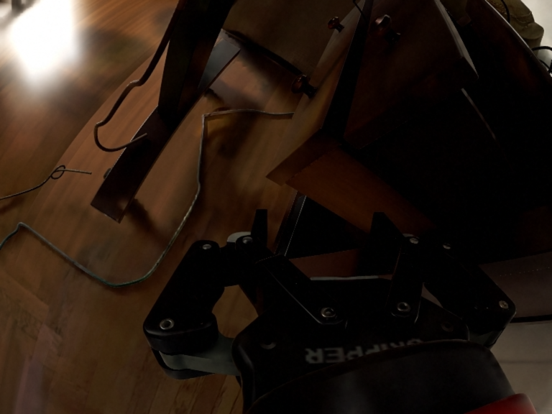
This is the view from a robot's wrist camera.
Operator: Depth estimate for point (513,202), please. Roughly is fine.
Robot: 16cm.
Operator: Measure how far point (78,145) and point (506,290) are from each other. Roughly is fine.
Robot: 90cm.
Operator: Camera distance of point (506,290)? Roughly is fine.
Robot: 21cm.
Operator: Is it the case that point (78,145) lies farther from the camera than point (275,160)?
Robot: Yes.
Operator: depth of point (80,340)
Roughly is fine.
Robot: 43cm.
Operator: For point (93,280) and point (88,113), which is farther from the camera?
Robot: Point (88,113).
